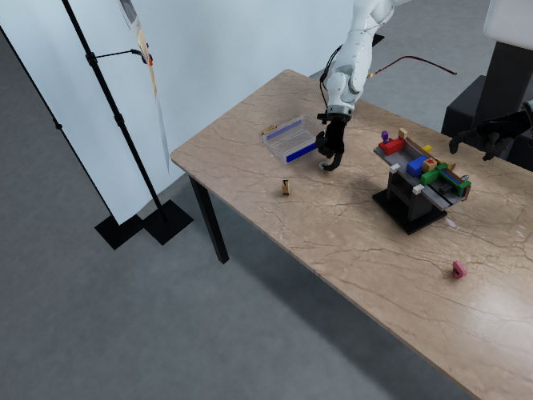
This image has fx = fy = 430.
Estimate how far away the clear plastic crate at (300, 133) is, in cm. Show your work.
Real size ≈ 20.8 cm
Opposite edges: (269, 151), (320, 126)
Size in the image = √((320 - 269)² + (151 - 126)²) = 57 px
Distance from the camera = focal length · real size / size in the image = 430 · 20.8 / 57 = 156.9 cm
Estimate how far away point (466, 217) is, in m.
1.23
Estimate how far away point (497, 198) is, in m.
1.26
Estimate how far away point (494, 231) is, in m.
1.19
